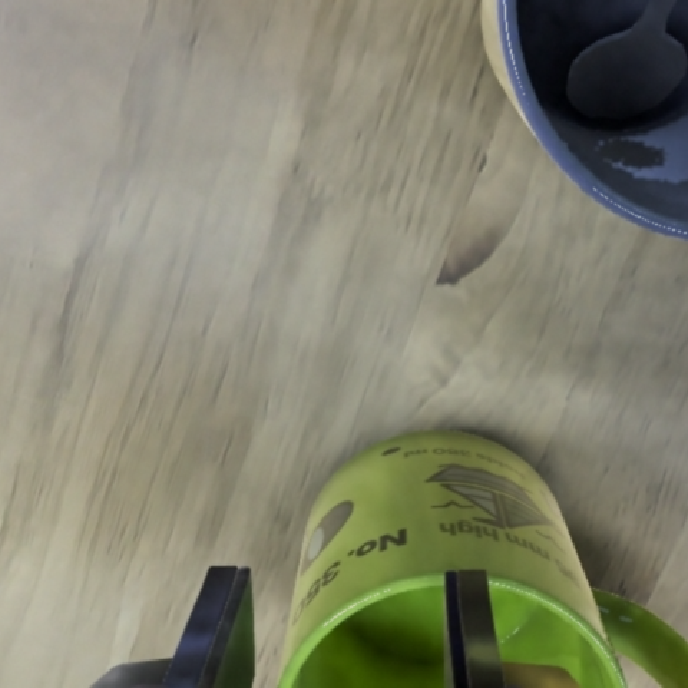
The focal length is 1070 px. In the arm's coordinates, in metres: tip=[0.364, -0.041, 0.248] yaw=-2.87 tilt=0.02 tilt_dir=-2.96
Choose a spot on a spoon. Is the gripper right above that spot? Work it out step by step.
Spoon: at (614, 60)
Where the gripper would land: (365, 364)
Error right in the picture: about 0.065 m
Error up in the picture: about 0.090 m
Picture right, in the arm's axes = (cos(yaw), sin(yaw)) = (cos(-2.87), sin(-2.87)) = (-0.963, -0.268)
Picture up, in the arm's axes = (-sin(yaw), cos(yaw)) = (0.268, -0.963)
Move = error right * picture right + error up * picture up = 0.065 * (-0.963, -0.268) + 0.090 * (0.268, -0.963) = (-0.038, -0.104) m
Target = tip + move = (0.364, -0.041) + (-0.038, -0.104) = (0.326, -0.145) m
Distance to move = sqrt((-0.038)^2 + (-0.104)^2) = 0.111 m
Lined up (within 0.02 m)? 0.111 >= 0.02, so no
